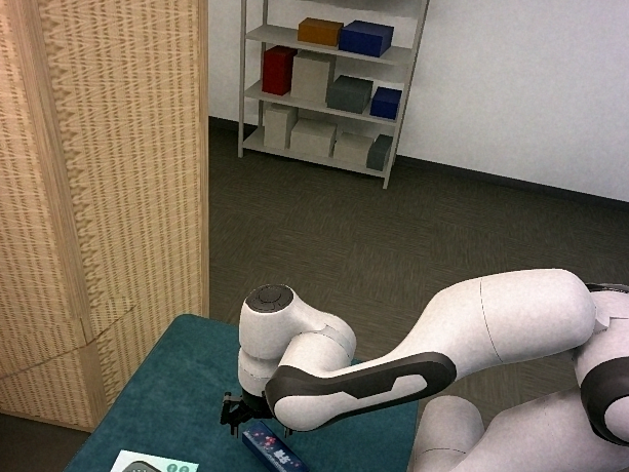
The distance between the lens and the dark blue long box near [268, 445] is 1.11 m.
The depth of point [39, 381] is 1.77 m.
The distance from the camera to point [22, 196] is 1.34 m.
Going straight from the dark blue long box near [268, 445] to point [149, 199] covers 0.86 m.
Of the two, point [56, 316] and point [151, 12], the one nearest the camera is point [151, 12].
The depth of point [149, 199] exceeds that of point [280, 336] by 0.85 m.
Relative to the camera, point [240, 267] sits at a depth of 2.85 m.
